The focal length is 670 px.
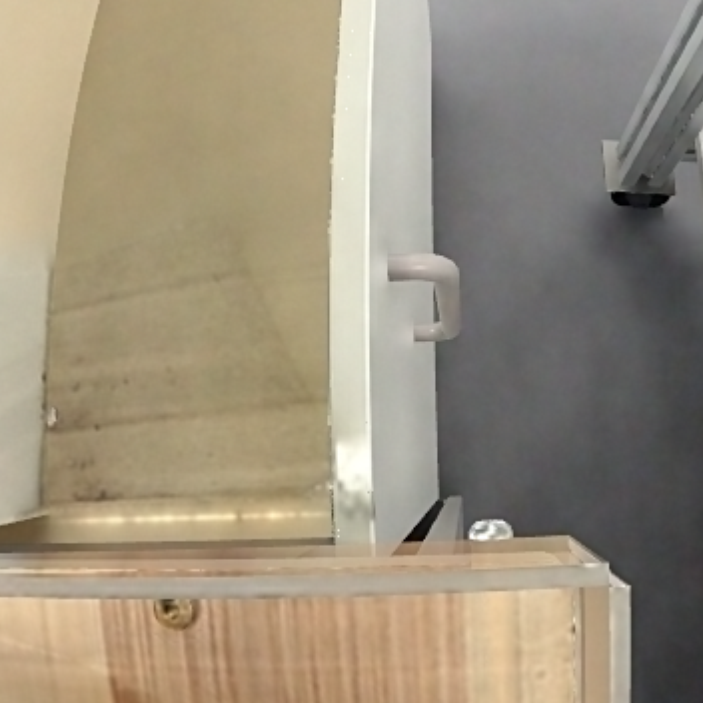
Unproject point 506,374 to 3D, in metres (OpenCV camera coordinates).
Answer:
(0.140, 0.020, 0.601)

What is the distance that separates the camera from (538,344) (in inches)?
23.66

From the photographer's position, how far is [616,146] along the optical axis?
55.2 centimetres

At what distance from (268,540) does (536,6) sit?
689mm

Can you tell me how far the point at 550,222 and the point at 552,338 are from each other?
0.11 meters

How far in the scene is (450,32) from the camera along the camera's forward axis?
0.67 metres

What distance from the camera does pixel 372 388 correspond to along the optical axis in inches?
7.18

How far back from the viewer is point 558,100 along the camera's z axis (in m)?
0.64

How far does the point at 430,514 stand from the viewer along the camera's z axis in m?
0.57

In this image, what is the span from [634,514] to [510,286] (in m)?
0.24

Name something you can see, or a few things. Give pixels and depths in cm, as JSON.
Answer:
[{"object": "white furniture", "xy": [366, 214], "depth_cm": 18.6}]

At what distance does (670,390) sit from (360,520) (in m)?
0.49

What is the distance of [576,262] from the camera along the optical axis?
1.996 ft

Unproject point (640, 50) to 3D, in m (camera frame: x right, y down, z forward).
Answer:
(0.287, -0.340, 0.638)

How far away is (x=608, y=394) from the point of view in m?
0.58
